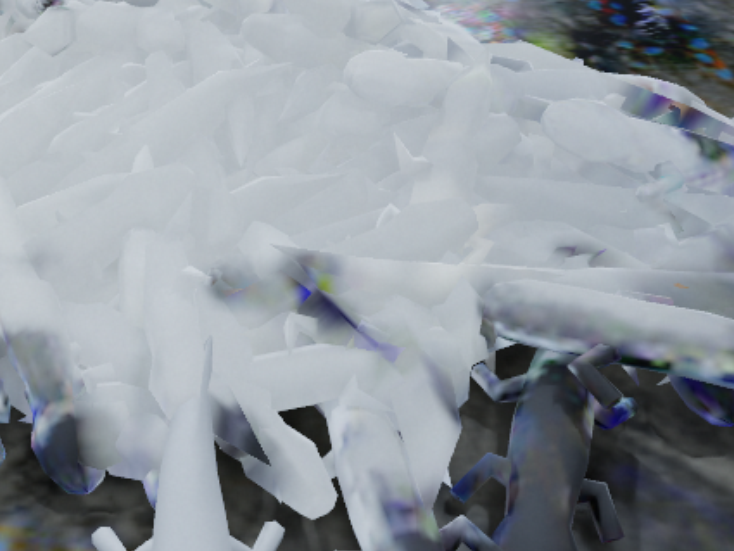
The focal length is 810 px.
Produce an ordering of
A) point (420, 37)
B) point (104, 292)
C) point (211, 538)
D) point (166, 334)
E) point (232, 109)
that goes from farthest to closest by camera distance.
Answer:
point (420, 37)
point (232, 109)
point (104, 292)
point (166, 334)
point (211, 538)

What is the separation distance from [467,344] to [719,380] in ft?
0.132

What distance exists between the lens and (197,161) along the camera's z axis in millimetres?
179

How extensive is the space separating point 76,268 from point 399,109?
3.34 inches

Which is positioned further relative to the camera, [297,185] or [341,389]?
[297,185]

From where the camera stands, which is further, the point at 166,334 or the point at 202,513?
the point at 166,334

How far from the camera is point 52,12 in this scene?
7.98 inches

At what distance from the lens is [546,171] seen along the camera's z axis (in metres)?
0.192

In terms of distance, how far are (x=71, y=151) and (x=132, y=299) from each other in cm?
4.7

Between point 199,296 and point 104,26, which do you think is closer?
point 199,296

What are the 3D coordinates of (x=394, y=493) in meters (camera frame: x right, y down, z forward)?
(0.005, 0.035, 0.132)

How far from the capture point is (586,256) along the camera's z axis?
0.583 ft

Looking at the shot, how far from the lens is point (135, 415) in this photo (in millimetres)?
140

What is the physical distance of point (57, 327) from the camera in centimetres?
14.9

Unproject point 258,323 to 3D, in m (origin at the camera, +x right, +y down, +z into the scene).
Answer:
(-0.021, 0.009, 0.158)

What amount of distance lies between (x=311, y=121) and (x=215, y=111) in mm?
23

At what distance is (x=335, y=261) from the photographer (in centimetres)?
16.3

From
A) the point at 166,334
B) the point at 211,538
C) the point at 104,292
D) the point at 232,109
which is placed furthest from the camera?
the point at 232,109

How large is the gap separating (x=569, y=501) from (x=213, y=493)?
61mm

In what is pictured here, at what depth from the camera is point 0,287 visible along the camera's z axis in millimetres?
151

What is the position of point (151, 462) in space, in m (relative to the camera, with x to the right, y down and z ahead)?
(-0.037, 0.032, 0.135)

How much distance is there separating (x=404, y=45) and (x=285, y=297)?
96mm

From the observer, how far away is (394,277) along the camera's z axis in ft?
0.536
